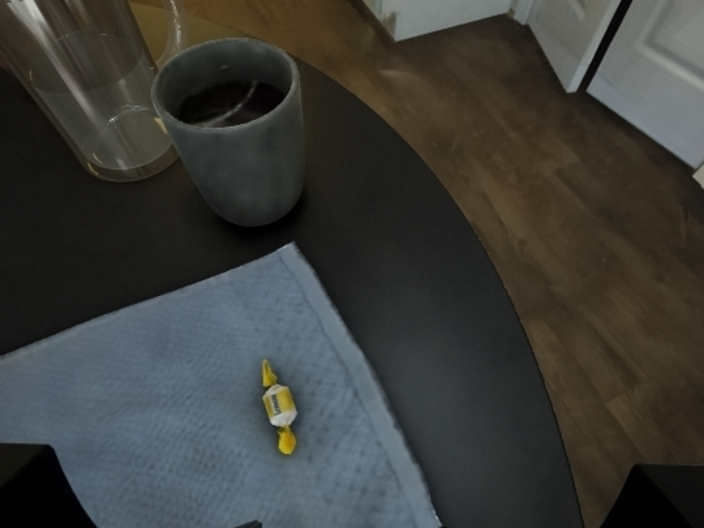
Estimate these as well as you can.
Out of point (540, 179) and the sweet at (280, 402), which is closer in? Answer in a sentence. Between point (540, 179) and the sweet at (280, 402), the lens is nearest to the sweet at (280, 402).
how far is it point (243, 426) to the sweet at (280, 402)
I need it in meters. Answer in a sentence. As the crow flies, point (243, 426) to the sweet at (280, 402) is 0.03 meters.
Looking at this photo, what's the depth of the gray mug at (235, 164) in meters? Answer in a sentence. The range from the camera to the gray mug at (235, 164) is 0.27 meters.
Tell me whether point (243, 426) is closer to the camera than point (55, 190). yes
